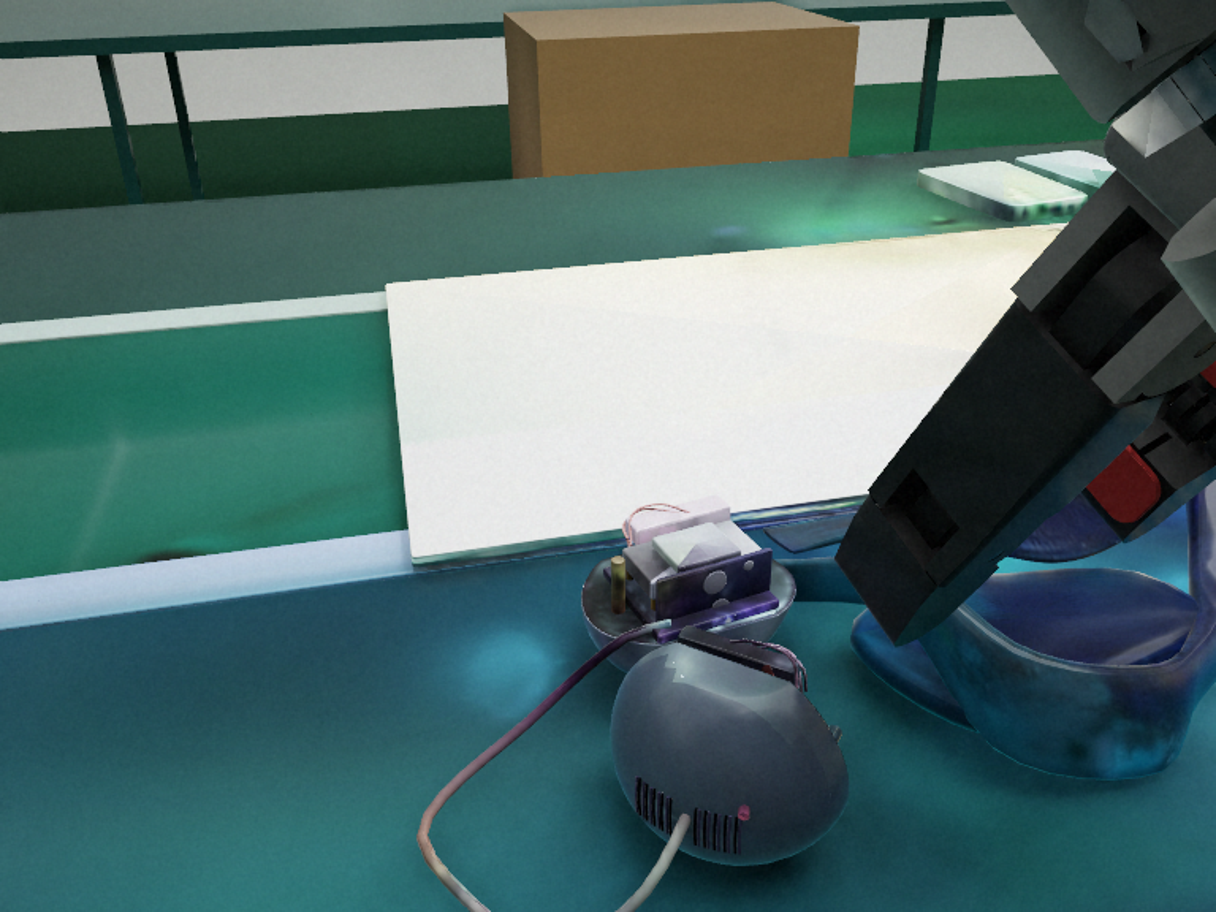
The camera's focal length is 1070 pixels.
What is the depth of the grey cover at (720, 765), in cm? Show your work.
Physical size: about 8.6 cm
Edge pixels: (616, 770), (845, 761)
Size in the image = sqrt((845 - 616)^2 + (770 - 761)^2) = 229 px
Distance = focal length * physical size / size in the image = 1070 * 8.6 / 229 = 40.2 cm
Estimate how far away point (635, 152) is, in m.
2.062
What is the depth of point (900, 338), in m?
0.853
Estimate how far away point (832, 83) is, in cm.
208.0
